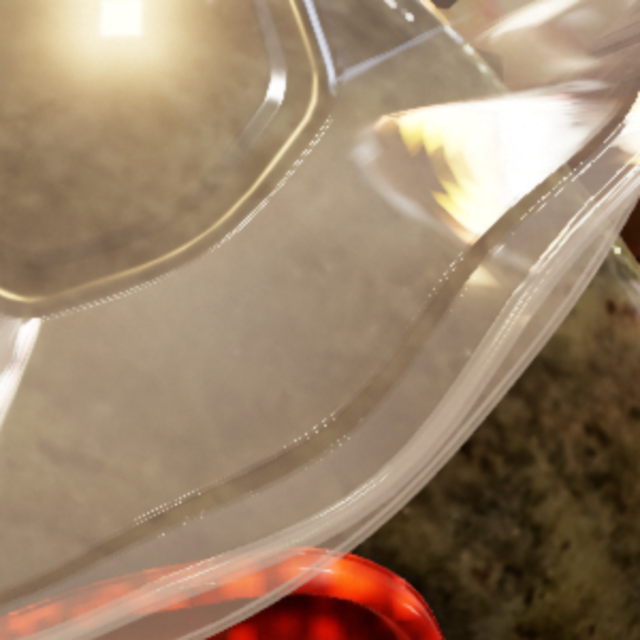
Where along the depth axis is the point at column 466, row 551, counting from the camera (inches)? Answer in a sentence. The point at column 466, row 551 sits about 6.2 inches away.
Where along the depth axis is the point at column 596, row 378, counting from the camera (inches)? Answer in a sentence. The point at column 596, row 378 sits about 6.2 inches away.
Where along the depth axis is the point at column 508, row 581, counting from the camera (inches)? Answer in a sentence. The point at column 508, row 581 sits about 6.3 inches away.
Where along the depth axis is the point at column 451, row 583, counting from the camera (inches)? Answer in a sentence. The point at column 451, row 583 sits about 6.2 inches away.
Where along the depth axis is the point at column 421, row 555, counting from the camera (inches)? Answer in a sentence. The point at column 421, row 555 sits about 6.1 inches away.
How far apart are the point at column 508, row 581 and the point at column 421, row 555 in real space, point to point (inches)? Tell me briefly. approx 1.1 inches
